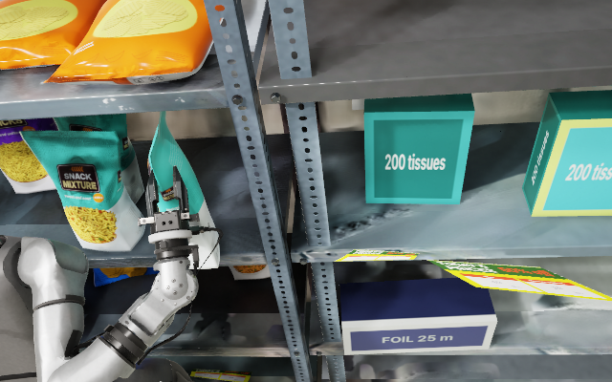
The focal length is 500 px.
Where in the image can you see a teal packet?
(70, 169)

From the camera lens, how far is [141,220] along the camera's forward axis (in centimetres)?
74.8

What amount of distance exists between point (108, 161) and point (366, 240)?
0.509 m

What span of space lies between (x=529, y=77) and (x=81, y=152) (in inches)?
29.92

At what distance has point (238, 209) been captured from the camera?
1.083m

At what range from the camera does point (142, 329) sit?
0.719 meters

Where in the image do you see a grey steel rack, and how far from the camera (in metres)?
(269, 190), 0.859 metres

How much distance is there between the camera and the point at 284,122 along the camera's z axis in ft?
4.137

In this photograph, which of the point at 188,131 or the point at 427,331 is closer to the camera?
the point at 427,331

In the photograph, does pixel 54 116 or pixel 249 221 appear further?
pixel 249 221

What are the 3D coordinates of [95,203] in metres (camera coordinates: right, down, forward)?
(-0.399, 0.024, 0.953)

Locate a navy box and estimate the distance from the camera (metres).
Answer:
[432, 310], 1.143 metres

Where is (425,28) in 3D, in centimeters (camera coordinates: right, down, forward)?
(18.6, -25.5, 78.7)

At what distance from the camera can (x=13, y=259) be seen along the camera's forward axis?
2.488 ft

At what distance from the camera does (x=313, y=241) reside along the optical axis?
38.55 inches

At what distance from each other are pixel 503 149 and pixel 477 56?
47.5cm

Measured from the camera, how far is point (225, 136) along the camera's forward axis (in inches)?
51.69

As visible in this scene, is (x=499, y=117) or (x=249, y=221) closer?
(x=249, y=221)

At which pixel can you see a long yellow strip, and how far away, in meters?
(222, 374), 1.621 meters

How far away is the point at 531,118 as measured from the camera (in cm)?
123.0

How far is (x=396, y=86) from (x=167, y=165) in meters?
0.372
